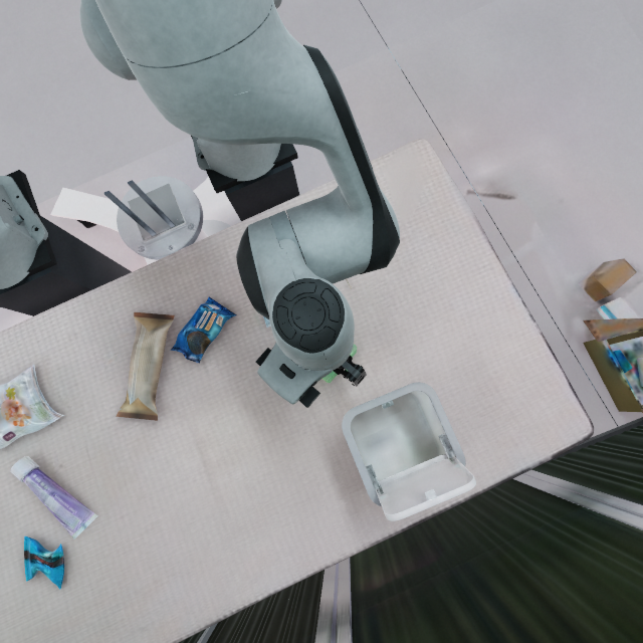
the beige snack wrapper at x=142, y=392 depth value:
824 millimeters.
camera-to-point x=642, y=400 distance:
1446 millimeters.
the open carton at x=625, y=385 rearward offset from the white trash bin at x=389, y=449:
586 millimeters.
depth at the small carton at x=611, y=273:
1469 millimeters.
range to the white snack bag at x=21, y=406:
840 millimeters.
